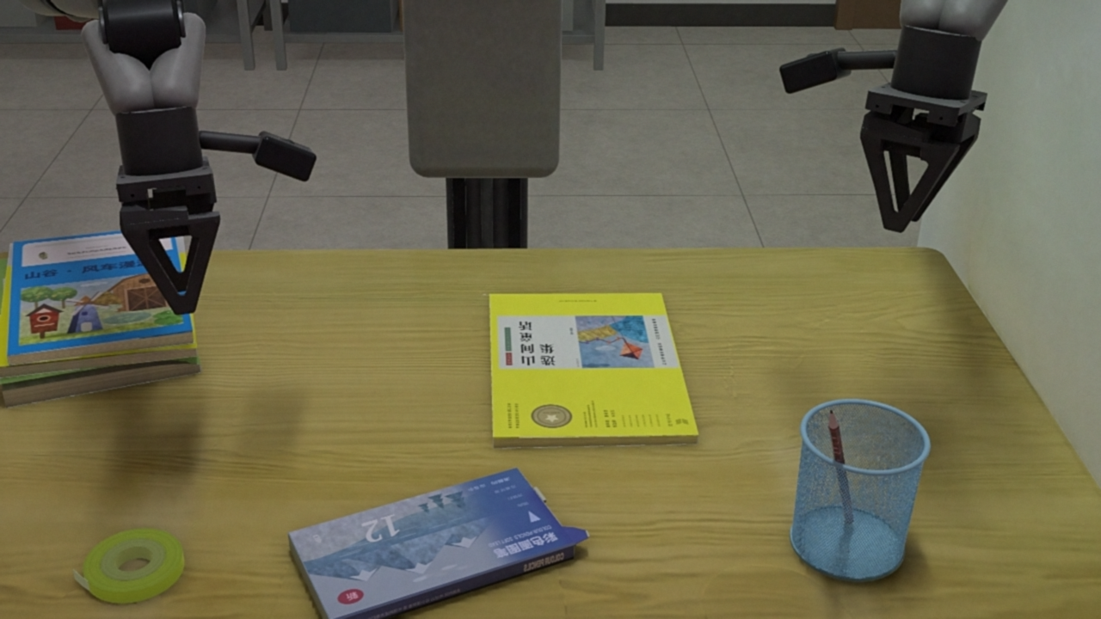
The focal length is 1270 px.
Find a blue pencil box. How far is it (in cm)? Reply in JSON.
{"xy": [406, 561], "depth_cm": 90.6}
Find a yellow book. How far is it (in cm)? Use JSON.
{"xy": [622, 383], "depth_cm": 112.1}
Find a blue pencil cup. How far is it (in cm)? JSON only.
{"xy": [823, 553], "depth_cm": 91.5}
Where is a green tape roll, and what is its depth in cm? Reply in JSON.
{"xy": [99, 575], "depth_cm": 89.7}
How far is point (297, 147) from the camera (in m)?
0.94
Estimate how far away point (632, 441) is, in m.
1.05
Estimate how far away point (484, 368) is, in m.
1.16
